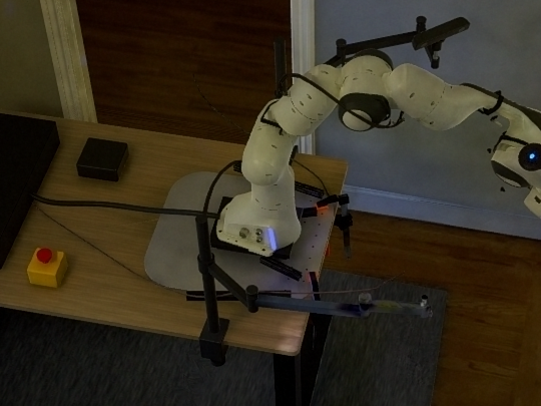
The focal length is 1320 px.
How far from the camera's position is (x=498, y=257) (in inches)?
177.89

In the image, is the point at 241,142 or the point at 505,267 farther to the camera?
the point at 241,142

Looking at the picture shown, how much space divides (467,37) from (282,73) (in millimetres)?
743

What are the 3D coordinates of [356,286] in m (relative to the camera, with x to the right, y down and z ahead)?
(0.288, 0.280, 4.446)

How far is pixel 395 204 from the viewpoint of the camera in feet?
15.11

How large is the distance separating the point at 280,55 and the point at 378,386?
1.23m

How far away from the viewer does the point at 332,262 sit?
4527mm

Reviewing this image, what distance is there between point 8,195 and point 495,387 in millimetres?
1647

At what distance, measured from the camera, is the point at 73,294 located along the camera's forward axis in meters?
3.46

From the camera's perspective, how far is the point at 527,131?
307.8 cm

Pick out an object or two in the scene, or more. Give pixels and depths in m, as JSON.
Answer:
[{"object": "small black box", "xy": [96, 163], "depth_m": 3.698}, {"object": "emergency stop box", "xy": [51, 275], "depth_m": 3.433}]

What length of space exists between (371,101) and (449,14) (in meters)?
1.06

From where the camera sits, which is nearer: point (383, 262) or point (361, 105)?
point (361, 105)

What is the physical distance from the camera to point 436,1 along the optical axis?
3.91 m

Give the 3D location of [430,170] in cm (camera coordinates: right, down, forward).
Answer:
(53.8, -10.8, 444.6)

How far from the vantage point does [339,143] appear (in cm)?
445.5

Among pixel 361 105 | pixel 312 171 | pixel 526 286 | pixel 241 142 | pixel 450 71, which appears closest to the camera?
pixel 361 105

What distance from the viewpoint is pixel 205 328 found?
3.36 metres
